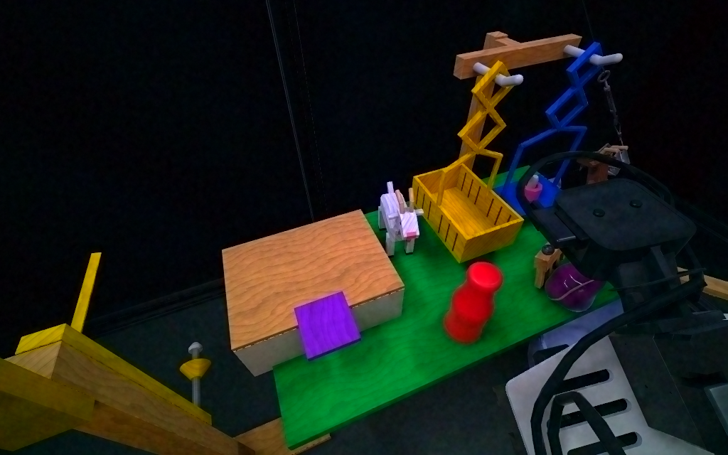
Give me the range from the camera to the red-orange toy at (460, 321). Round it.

It's roughly 22 cm from the lens.

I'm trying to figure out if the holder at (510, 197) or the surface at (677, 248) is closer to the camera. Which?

the surface at (677, 248)

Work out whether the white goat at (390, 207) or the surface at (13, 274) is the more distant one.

The surface at (13, 274) is the more distant one.

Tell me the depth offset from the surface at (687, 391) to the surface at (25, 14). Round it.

I'd say 9 cm.

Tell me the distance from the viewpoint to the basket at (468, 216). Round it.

It's 31 cm away.

